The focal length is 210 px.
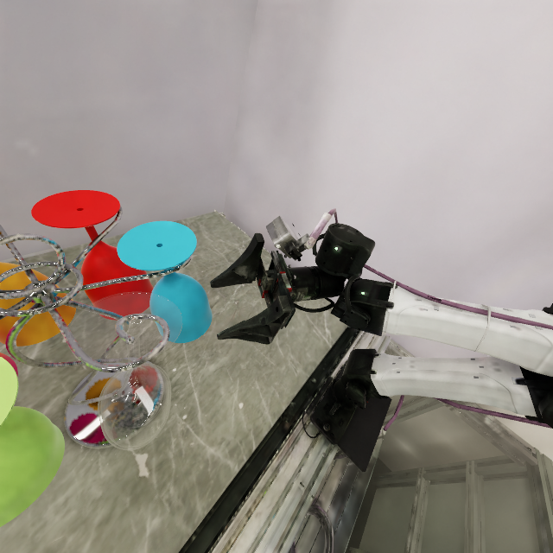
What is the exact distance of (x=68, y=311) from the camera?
300mm

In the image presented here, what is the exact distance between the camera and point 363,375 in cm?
39.5

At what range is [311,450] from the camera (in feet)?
1.417

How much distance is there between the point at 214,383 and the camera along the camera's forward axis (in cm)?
46.1

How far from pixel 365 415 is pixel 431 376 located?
0.229 metres

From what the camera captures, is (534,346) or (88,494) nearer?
(534,346)

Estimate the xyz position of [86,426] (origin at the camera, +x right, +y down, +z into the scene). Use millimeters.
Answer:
(-308, 244, 348)

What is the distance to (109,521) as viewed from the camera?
0.992ft

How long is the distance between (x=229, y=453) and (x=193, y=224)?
72.1cm

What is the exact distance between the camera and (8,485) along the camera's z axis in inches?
6.19

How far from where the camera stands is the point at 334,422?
1.504ft

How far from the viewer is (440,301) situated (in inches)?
11.51

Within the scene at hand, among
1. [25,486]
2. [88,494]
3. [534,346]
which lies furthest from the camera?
[88,494]

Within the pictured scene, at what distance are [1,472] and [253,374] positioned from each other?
382 millimetres

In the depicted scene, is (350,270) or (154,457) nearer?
(350,270)

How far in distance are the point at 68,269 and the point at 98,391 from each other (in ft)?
1.006

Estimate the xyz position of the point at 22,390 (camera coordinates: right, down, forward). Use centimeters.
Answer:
(-44.1, 19.8, 37.1)
